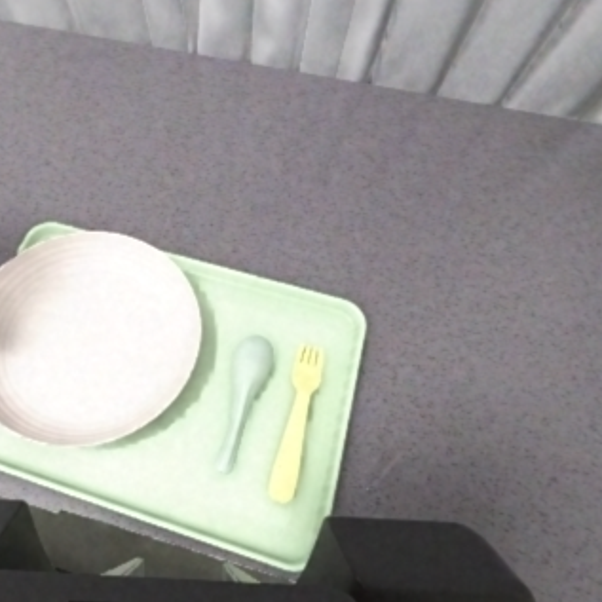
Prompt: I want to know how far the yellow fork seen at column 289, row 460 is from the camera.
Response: 322 millimetres

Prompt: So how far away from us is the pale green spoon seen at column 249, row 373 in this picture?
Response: 343 millimetres

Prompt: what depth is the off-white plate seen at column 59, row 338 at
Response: 324 millimetres

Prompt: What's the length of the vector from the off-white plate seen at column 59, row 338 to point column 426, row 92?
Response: 594 millimetres

